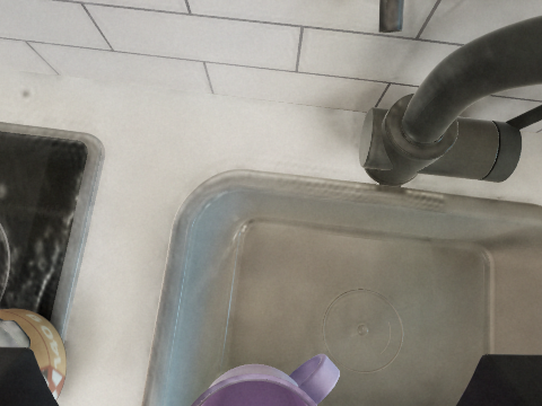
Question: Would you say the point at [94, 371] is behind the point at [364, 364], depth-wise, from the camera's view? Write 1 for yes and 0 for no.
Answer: 0

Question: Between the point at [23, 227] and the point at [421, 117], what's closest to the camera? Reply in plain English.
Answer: Comparing how far the point at [23, 227] and the point at [421, 117] are from the camera, the nearer is the point at [421, 117].

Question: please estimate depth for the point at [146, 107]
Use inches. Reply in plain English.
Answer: From where the picture was taken, the point at [146, 107] is about 9.4in away.

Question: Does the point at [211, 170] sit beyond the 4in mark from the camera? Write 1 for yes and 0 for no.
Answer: 1

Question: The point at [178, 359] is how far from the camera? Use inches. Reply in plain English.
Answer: In camera coordinates, the point at [178, 359] has a depth of 8.4in.

